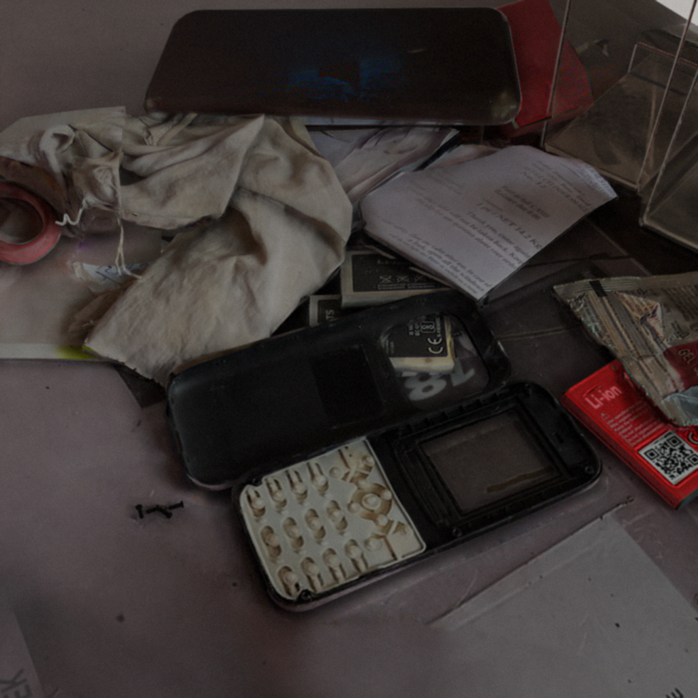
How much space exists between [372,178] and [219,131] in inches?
2.54

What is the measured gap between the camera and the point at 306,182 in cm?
32.9

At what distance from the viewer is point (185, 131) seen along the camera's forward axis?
345mm

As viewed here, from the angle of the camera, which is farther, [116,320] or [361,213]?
[361,213]

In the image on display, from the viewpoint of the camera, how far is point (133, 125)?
34.6 cm

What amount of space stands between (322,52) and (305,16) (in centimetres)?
2.2

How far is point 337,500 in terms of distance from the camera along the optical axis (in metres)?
0.274

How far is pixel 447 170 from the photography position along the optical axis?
36.0 centimetres

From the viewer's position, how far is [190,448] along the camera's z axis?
28.7 cm

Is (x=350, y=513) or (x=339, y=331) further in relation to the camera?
(x=339, y=331)

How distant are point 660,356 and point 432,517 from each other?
103 mm

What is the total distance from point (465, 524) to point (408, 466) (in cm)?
2.7

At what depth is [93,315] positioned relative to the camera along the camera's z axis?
1.038ft

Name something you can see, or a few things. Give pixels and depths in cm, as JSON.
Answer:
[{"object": "dark phone case", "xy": [329, 59], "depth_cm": 36.5}, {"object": "white keypad", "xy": [292, 532], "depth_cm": 26.5}, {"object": "white printed paper", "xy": [473, 225], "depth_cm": 33.7}, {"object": "cream rag", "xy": [234, 233], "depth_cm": 32.1}, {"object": "black phone back shell", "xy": [240, 416], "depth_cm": 29.4}]

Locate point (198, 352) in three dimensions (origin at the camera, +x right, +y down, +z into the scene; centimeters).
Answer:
(-5.3, 0.1, 30.6)

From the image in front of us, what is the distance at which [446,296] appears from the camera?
0.321 meters

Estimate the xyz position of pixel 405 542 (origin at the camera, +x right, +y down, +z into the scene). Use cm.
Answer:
(1.7, 5.9, 26.4)

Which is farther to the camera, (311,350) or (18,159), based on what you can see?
(18,159)
